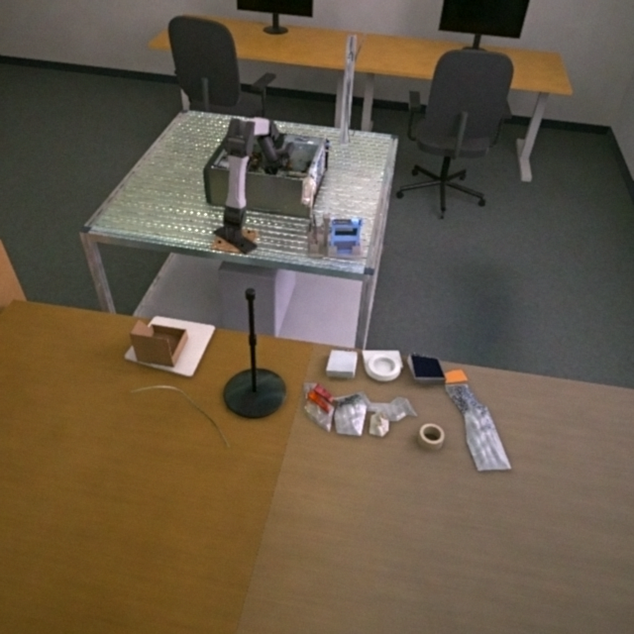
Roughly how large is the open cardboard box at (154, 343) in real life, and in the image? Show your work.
True size: about 17.9 cm
Edge pixels: (130, 339), (183, 349)
Size in pixels = sqrt((183 - 130)^2 + (349 - 339)^2) = 54 px
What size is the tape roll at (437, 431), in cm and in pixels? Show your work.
True size: about 8.0 cm
Edge pixels: (430, 423), (430, 450)
Size in pixels = 450 - 423 = 27 px
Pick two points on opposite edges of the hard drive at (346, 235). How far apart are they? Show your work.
True size: about 11.2 cm
Edge pixels: (330, 235), (359, 235)
Size in pixels = 359 - 330 = 29 px
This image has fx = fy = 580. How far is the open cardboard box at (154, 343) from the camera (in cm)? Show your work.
Distance = focal length * true size / size in pixels = 580 * 17.9 / 54 = 192.3 cm
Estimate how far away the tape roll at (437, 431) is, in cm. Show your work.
Distance = focal length * true size / size in pixels = 580 * 8.0 / 27 = 171.9 cm
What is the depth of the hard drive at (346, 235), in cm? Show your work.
Distance = focal length * true size / size in pixels = 580 * 11.2 / 29 = 224.0 cm
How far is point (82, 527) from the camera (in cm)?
151.9
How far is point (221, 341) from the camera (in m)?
2.03
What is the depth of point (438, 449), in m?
1.74
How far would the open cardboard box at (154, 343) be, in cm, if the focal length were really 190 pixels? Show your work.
Distance = focal length * true size / size in pixels = 190 * 17.9 / 54 = 63.0 cm
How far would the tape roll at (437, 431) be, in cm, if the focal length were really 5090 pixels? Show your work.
Distance = focal length * true size / size in pixels = 5090 * 8.0 / 27 = 1508.1 cm
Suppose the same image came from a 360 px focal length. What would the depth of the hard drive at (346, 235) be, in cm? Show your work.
Distance = focal length * true size / size in pixels = 360 * 11.2 / 29 = 139.0 cm
